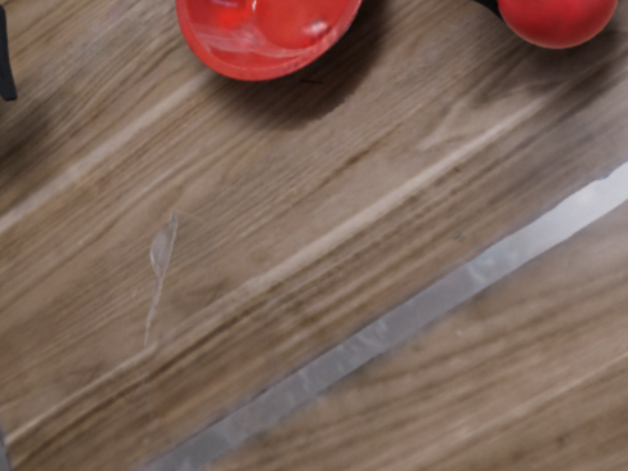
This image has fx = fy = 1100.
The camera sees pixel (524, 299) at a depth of 722 mm.
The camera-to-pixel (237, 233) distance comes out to 833 mm.
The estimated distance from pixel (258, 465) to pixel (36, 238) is 283 mm.
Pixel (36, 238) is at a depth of 924 mm.
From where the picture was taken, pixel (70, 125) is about 929 mm away.
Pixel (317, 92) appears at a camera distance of 822 mm.
